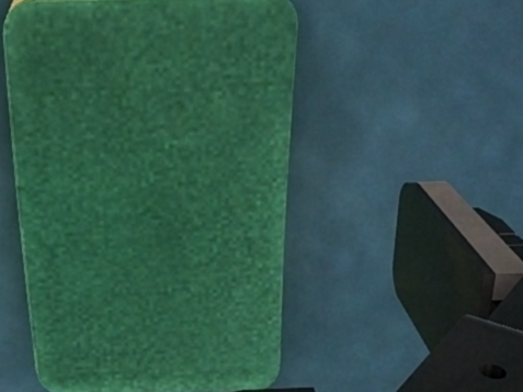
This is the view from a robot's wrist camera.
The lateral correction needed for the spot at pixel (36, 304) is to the left.
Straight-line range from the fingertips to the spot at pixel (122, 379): 0.09 m.
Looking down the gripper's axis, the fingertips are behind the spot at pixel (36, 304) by 0.05 m.
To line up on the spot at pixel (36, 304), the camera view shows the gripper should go down.
